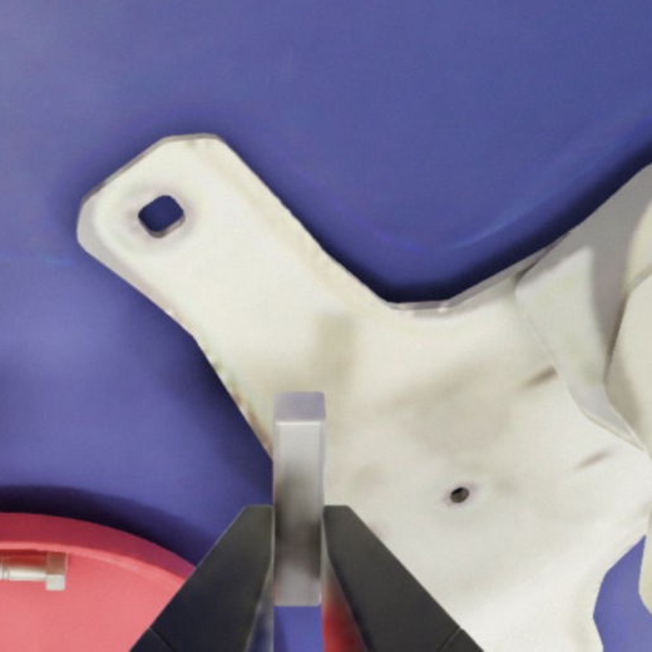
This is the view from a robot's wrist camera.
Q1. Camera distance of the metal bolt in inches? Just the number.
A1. 7.1

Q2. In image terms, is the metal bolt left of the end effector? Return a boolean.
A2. true

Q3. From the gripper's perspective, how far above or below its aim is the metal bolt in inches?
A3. 1.5 down

